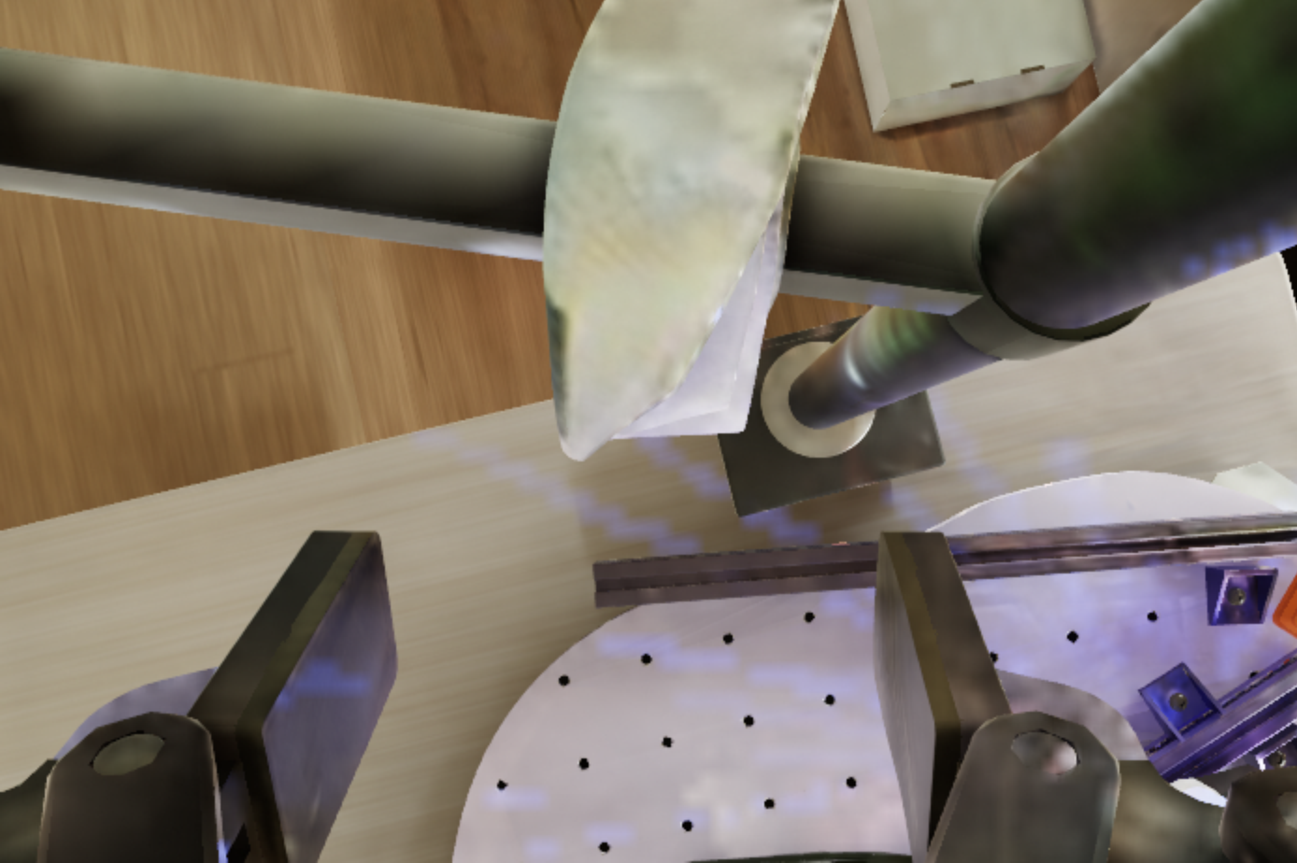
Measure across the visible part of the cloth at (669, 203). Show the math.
Physical size ≈ 4.0 cm
Edges: (547, 176), (788, 230)
Size in pixels = √((788 − 547)² + (230 − 176)²) = 247 px
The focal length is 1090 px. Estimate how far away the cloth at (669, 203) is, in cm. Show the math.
Distance = focal length × physical size ÷ size in pixels = 1090 × 4.0 ÷ 247 = 17.7 cm
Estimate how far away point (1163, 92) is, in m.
0.11
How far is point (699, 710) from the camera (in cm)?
50.8
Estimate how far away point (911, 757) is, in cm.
11.0
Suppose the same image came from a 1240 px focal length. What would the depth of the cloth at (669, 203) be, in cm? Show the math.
Distance = focal length × physical size ÷ size in pixels = 1240 × 4.0 ÷ 247 = 20.1 cm
